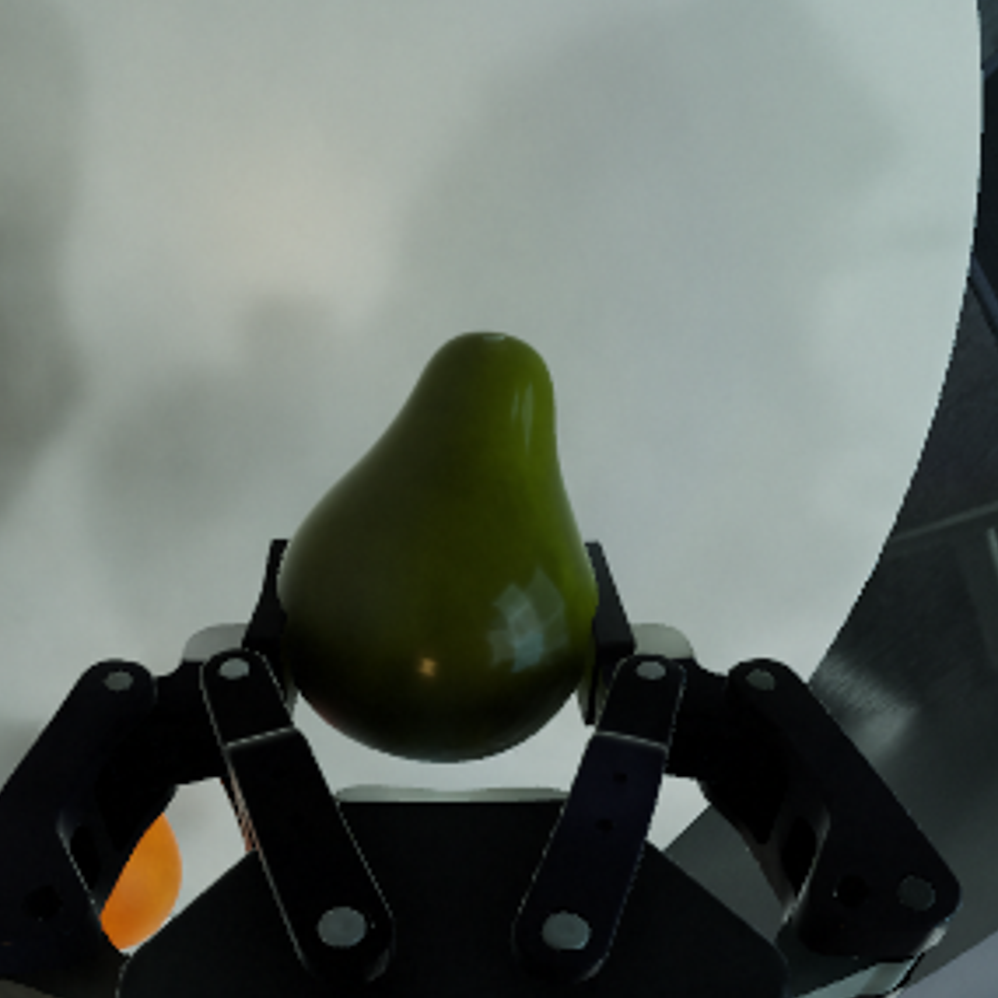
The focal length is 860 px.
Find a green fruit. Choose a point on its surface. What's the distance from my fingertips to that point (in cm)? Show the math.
Where the fingertips would meet: at (434, 572), depth: about 18.7 cm
Green fruit: at (439, 593), depth: about 13.8 cm
Forward = object depth - fingertip depth = 13.8 - 18.7 = -4.9 cm
Right of the fingertips: about -0.1 cm
Down from the fingertips: about -0.2 cm
Total distance = sqrt(forward^2 + right^2 + down^2) = sqrt((-4.9)^2 + (-0.1)^2 + (-0.2)^2) = 4.9 cm
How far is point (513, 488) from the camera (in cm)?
14.8
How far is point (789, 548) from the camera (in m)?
0.27
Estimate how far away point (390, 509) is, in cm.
14.6
